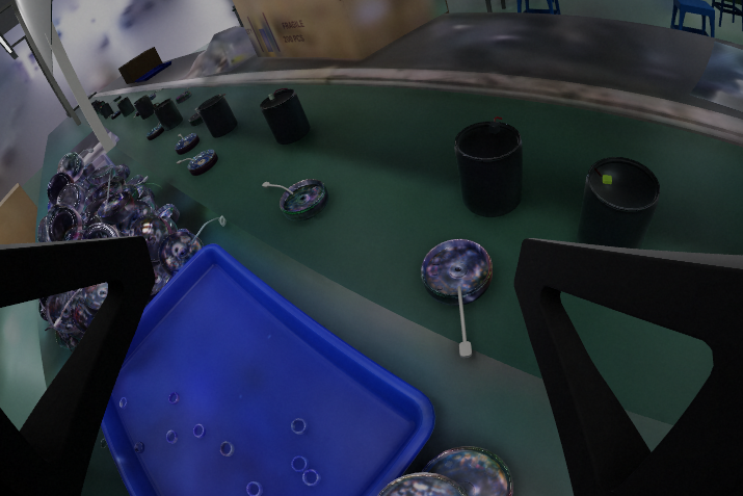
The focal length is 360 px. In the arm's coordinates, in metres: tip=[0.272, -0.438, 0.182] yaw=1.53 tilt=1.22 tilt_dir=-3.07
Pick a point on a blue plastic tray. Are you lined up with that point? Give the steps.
Blue plastic tray: at (280, 375)
Where the gripper would land if lowered straight down: (427, 422)
Gap right in the picture ≈ -0.127 m
Gap up in the picture ≈ 0.057 m
Picture right, in the arm's axes = (cos(yaw), sin(yaw)) = (cos(1.53), sin(1.53)) = (0.041, 0.999)
Picture up, in the arm's axes = (-sin(yaw), cos(yaw)) = (-0.999, 0.041)
Move = gap right × picture right + gap up × picture up = -0.127 × (0.041, 0.999) + 0.057 × (-0.999, 0.041) = (-0.062, -0.125) m
Target = tip + move = (0.272, -0.438) + (-0.062, -0.125) = (0.210, -0.563) m
Distance to move = √((-0.062)² + (-0.125)²) = 0.140 m
Lined up (within 0.02 m)? 0.140 ≥ 0.02, so no
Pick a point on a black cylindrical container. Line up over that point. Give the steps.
Black cylindrical container: at (496, 180)
Where the gripper would land if lowered straight down: (427, 422)
Gap right in the picture ≈ 0.092 m
Gap up in the picture ≈ 0.193 m
Picture right, in the arm's axes = (cos(yaw), sin(yaw)) = (cos(1.53), sin(1.53)) = (0.041, 0.999)
Picture up, in the arm's axes = (-sin(yaw), cos(yaw)) = (-0.999, 0.041)
Move = gap right × picture right + gap up × picture up = 0.092 × (0.041, 0.999) + 0.193 × (-0.999, 0.041) = (-0.189, 0.100) m
Target = tip + move = (0.272, -0.438) + (-0.189, 0.100) = (0.083, -0.338) m
Distance to move = √((-0.189)² + 0.100²) = 0.214 m
Lined up already (within 0.02 m)? 0.214 ≥ 0.02, so no
